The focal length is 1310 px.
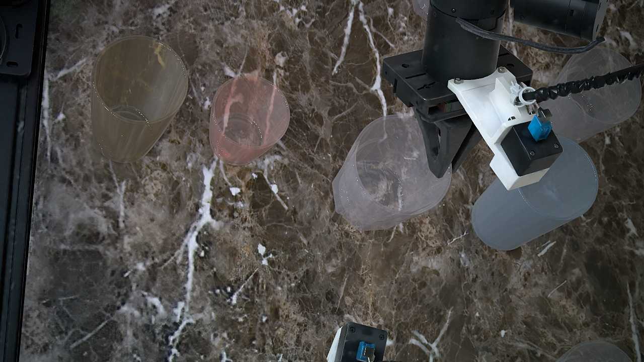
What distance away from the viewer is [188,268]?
1238 millimetres

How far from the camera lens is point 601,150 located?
4.560 ft

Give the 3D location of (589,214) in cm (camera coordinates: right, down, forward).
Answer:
(27.7, 3.5, 136.2)

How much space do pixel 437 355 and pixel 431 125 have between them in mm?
310

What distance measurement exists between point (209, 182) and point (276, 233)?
0.267ft

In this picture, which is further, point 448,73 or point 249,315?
point 249,315

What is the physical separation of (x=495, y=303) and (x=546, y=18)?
446 millimetres

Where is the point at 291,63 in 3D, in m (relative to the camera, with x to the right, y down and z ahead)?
(-0.031, -0.119, 1.333)

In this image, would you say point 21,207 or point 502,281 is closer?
point 21,207

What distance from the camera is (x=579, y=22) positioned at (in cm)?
91.7

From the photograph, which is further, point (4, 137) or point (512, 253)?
point (512, 253)

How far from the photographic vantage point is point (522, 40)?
0.934 metres

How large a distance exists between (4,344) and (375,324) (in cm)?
34.7

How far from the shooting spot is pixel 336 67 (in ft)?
4.410

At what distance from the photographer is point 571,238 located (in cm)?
134.8

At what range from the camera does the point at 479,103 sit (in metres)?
0.968

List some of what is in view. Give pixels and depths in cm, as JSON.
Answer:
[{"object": "yellow glass", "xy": [148, 69], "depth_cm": 120.0}, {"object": "pink glass", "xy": [246, 100], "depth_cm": 127.1}]

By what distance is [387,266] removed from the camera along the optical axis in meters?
1.288
